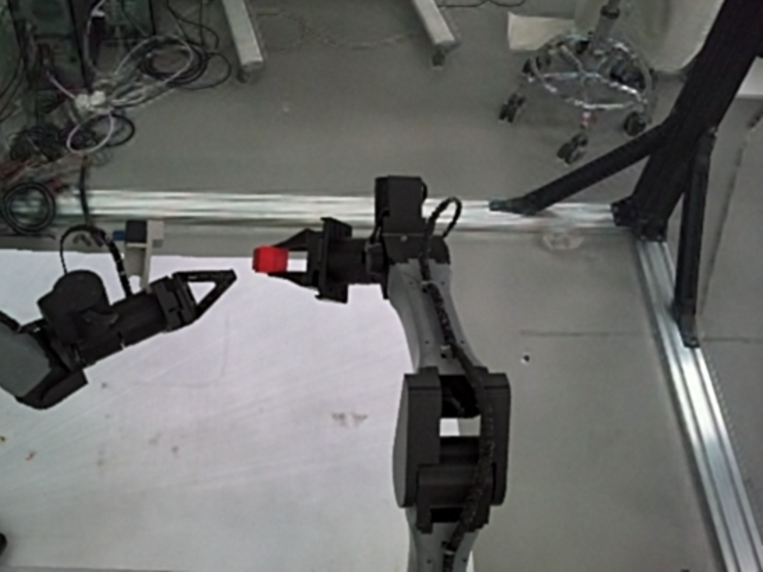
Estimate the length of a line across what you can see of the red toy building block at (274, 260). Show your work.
Physical size ≈ 4.5 cm
Endpoints: (252, 260), (288, 260)
Apparent size = 288 - 252 = 36 px
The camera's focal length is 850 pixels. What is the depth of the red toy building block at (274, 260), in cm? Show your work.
Distance from the camera = focal length · physical size / apparent size = 850 · 4.5 / 36 = 106.2 cm
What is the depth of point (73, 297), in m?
0.932
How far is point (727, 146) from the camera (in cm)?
254.3
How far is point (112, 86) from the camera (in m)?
2.515
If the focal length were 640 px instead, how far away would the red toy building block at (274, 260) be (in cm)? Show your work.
Distance from the camera = focal length · physical size / apparent size = 640 · 4.5 / 36 = 80.0 cm
